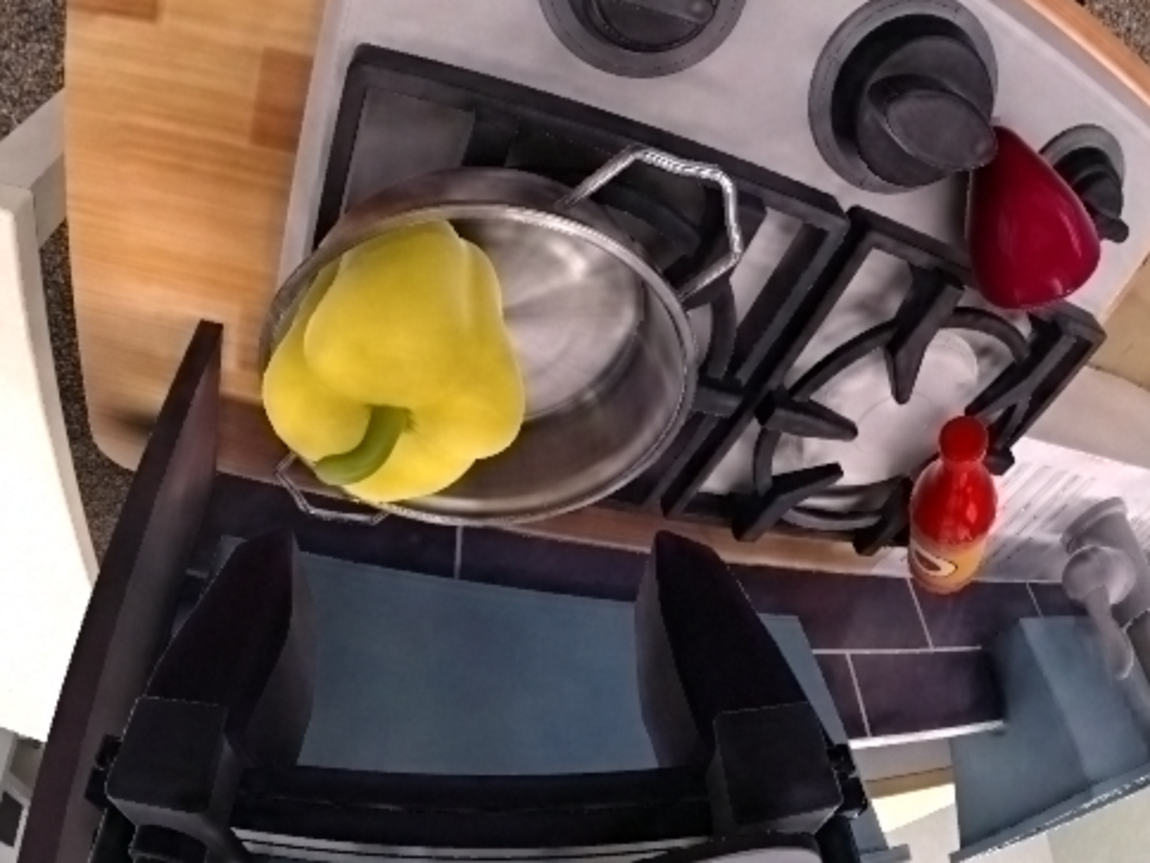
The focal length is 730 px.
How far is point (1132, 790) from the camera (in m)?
0.302
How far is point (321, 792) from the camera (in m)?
0.075
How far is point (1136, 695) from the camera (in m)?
0.262
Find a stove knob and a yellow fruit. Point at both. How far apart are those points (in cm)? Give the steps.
Stove knob: pixel (937, 103), depth ≈ 14.2 cm
Yellow fruit: pixel (376, 398), depth ≈ 12.8 cm
Gap in the image plane ≈ 14.1 cm
Depth gap = 14.2 − 12.8 = 1.4 cm
Distance = √(gap in the image plane² + depth gap²) = √(14.1² + 1.4²) = 14.2 cm
